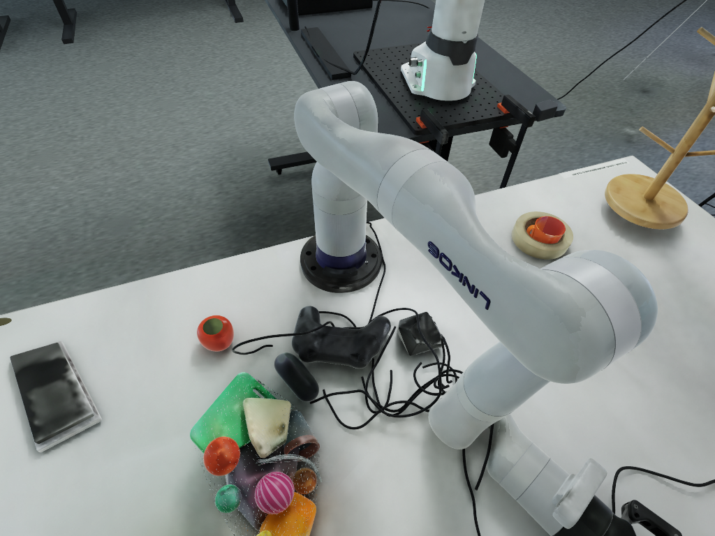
### Estimate how far from the lens the game controller at (359,349) is. Tell me briefly.
The game controller at (359,349) sits 0.671 m from the camera.

### Can you estimate how far the black rectangular slab at (64,410) is from the game controller at (359,349)? Use a full sentence.
The 3D distance between the game controller at (359,349) and the black rectangular slab at (64,410) comes to 0.442 m.

### What distance is the wooden mug tree at (669,206) from the camera at? Use a full sentence.
From where the picture was taken, the wooden mug tree at (669,206) is about 0.903 m away.

### Along the viewing direction, how far away is the point at (570,424)? Use a full sentence.
Looking through the camera, the point at (570,424) is about 0.649 m away.

### Which of the red toy tomato at (220,333) and the red orange cup at (552,227) is at the front, depth-wise? Use a full sentence.
Of the red toy tomato at (220,333) and the red orange cup at (552,227), the camera is closer to the red toy tomato.

